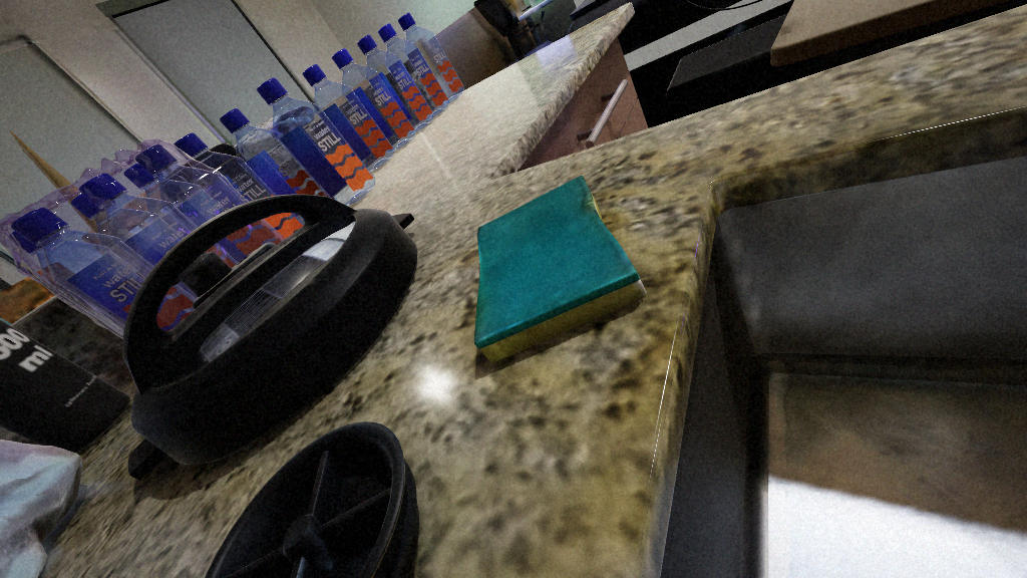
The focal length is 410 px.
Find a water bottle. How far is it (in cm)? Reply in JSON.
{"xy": [331, 177], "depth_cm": 58.8}
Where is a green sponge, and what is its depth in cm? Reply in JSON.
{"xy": [588, 276], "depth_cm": 17.3}
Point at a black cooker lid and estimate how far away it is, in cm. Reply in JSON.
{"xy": [293, 331], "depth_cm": 22.7}
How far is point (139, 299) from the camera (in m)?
0.25
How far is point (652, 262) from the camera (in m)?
0.18
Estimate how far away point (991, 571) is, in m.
0.17
